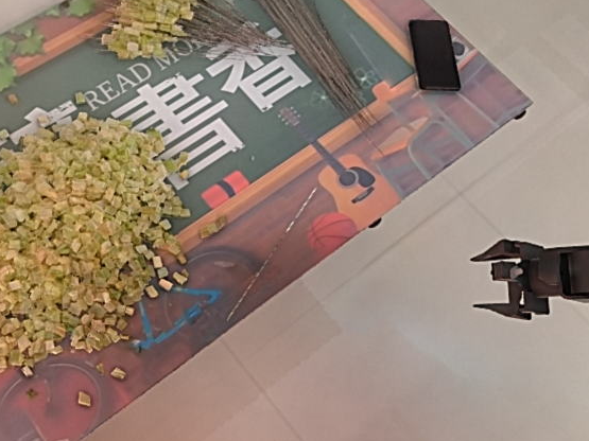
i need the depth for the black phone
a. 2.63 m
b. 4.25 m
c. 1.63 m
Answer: c
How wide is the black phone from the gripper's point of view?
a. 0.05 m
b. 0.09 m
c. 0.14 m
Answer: b
